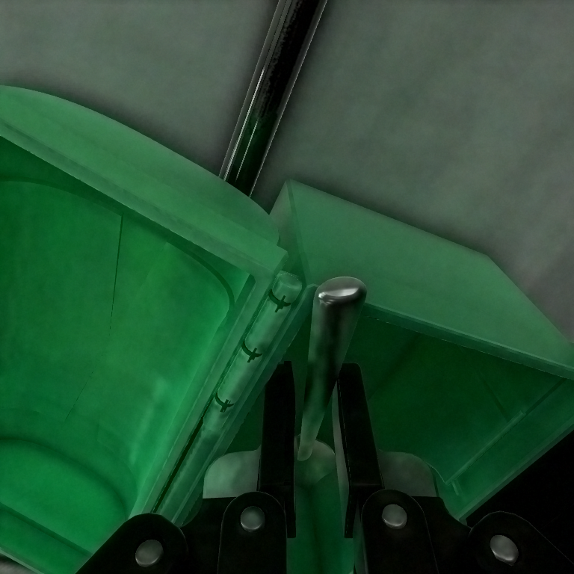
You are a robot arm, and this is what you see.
Q1. How far back from the lens is the teaspoon at pixel (340,303)?
A1. 2.8 inches.

Q2. hey which is further back, the spot at pixel (96,202) or the spot at pixel (356,317)
A2. The spot at pixel (96,202).

Q3. How far does the spot at pixel (356,317) sit from the teaspoon at pixel (340,303)?
A3. 0.3 inches.

